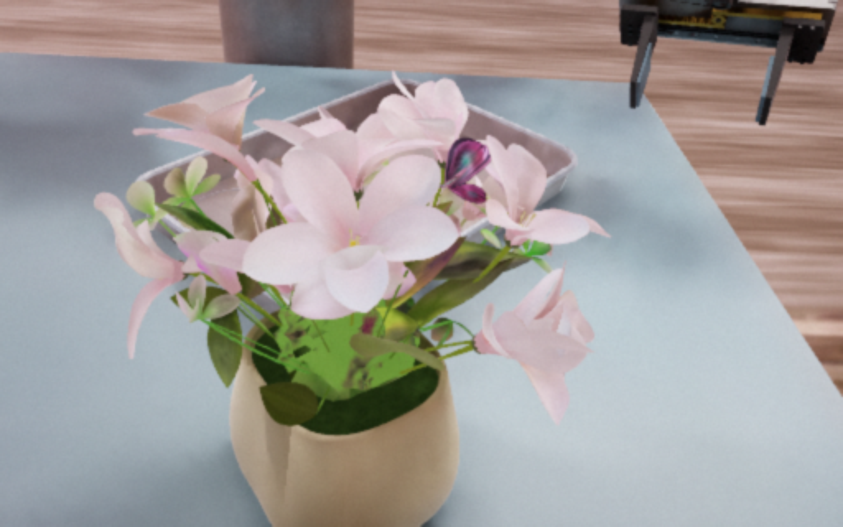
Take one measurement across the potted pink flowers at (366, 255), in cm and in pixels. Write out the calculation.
Physical size ~ 15.4 cm
Endpoints: (221, 380), (500, 142)
Apparent size = sqrt((500 - 221)**2 + (380 - 142)**2) = 367 px
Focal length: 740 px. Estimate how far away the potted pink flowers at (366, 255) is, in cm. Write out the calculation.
Distance from the camera = focal length * physical size / apparent size = 740 * 15.4 / 367 = 31.1 cm
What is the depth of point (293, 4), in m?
0.794
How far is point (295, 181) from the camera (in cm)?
25.3
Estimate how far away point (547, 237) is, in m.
0.289
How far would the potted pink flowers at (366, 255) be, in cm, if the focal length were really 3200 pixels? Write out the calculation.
Distance from the camera = focal length * physical size / apparent size = 3200 * 15.4 / 367 = 134.3 cm
